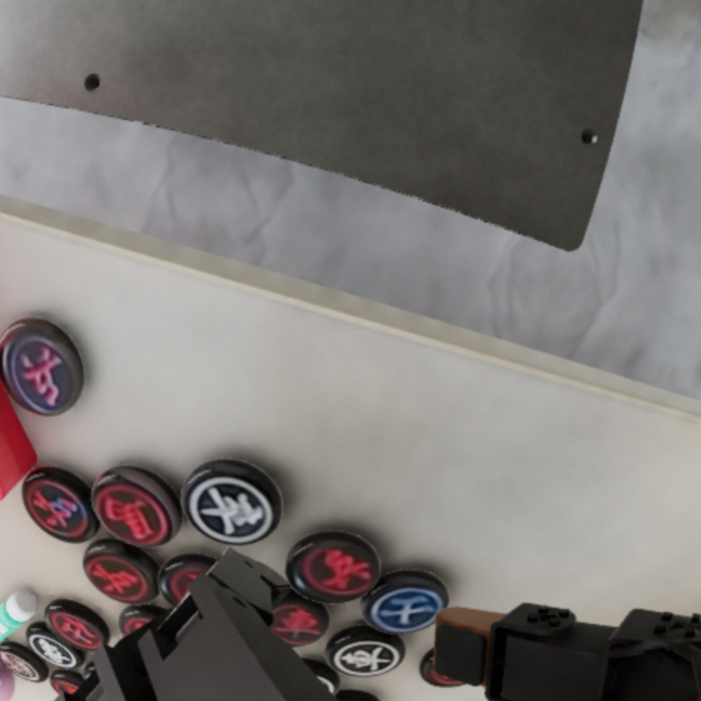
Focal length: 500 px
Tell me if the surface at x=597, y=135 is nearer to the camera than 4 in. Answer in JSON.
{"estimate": false}

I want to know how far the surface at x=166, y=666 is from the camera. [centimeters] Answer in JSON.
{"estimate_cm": 8.5}

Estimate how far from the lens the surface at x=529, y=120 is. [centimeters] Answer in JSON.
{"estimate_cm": 21.4}

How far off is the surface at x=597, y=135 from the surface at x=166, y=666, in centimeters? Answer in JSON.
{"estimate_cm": 27.4}

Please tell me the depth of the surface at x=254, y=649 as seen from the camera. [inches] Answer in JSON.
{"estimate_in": 3.1}

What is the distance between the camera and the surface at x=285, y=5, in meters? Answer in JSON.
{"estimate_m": 0.193}

